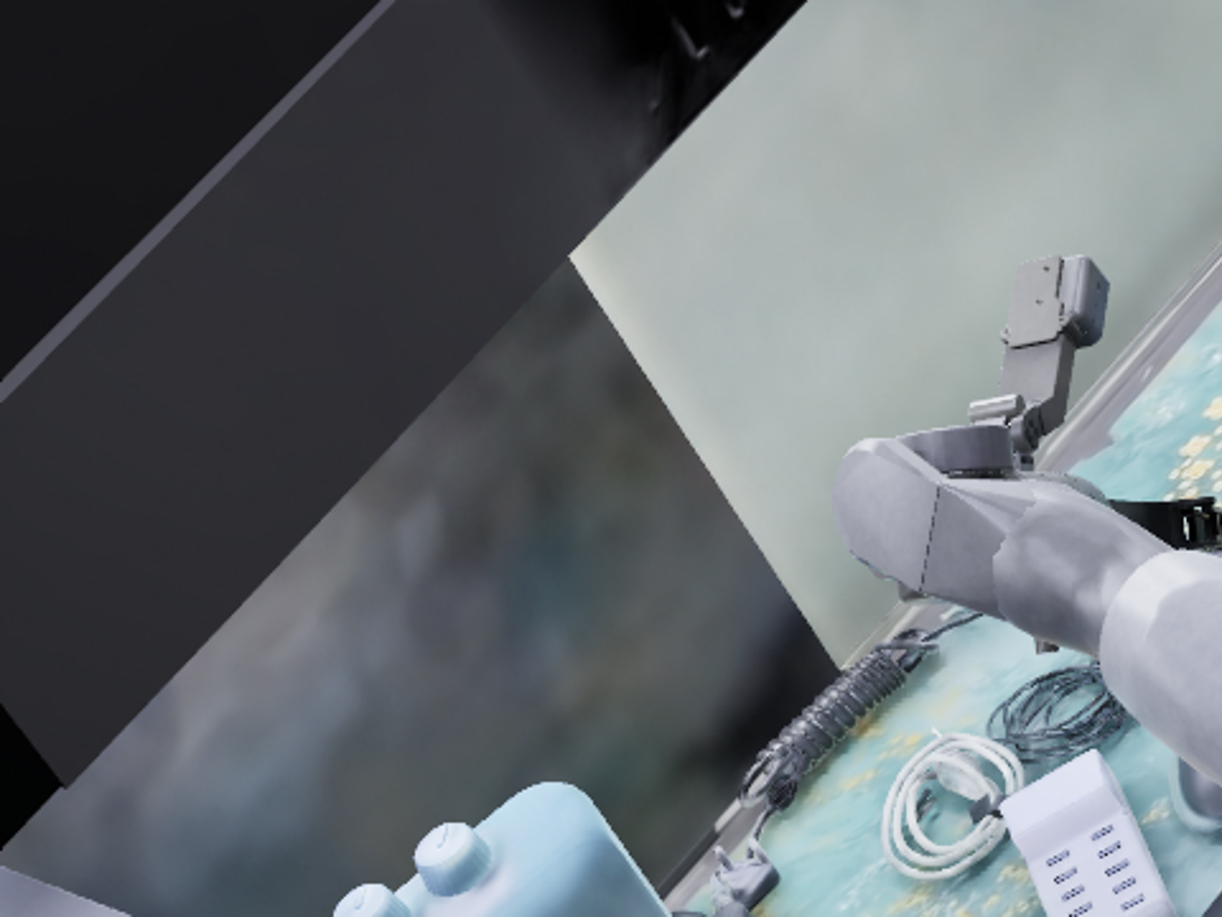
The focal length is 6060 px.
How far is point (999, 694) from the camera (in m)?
3.249
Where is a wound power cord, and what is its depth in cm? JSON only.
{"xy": [818, 727], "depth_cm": 327.0}
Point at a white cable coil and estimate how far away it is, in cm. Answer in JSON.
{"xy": [963, 767], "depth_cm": 316.9}
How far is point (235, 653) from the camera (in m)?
3.074
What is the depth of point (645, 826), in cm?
325.9
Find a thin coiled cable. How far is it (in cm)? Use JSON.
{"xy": [1093, 666], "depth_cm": 320.1}
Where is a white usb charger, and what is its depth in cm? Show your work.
Position in the image: (1116, 867)
Opposite edges: (1034, 878), (1140, 830)
Apparent size = √((1140 - 1034)² + (878 - 830)²) = 116 px
Real size ≈ 5.9 cm
Depth = focal length · real size / apparent size = 6060 · 5.9 / 116 = 308.2 cm
